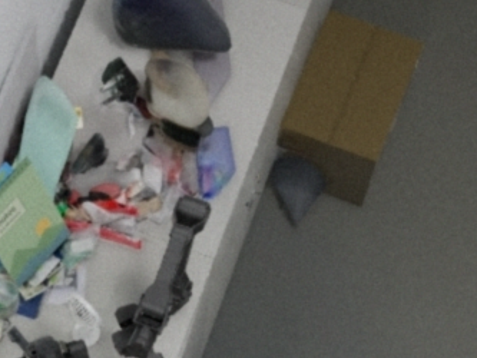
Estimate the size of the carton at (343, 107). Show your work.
Physical size ≈ 49.2 cm
Edge pixels: (319, 170), (376, 25)
Size in pixels = √((376 − 319)² + (170 − 25)²) = 156 px
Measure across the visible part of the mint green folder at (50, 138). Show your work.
Physical size ≈ 13.4 cm
Edge pixels: (23, 130), (71, 144)
Size in pixels = √((71 − 23)² + (144 − 130)²) = 50 px
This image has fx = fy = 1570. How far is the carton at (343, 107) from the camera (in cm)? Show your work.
Depth = focal length × physical size / size in pixels = 1570 × 49.2 / 156 = 495.2 cm
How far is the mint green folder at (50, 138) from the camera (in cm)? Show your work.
Depth = focal length × physical size / size in pixels = 1570 × 13.4 / 50 = 420.8 cm
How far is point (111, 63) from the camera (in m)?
4.251
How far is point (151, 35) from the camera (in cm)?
425.9
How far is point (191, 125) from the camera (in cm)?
417.6
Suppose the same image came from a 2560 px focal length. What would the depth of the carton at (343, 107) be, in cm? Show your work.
Depth = focal length × physical size / size in pixels = 2560 × 49.2 / 156 = 807.4 cm
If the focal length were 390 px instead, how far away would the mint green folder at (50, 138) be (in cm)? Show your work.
Depth = focal length × physical size / size in pixels = 390 × 13.4 / 50 = 104.5 cm
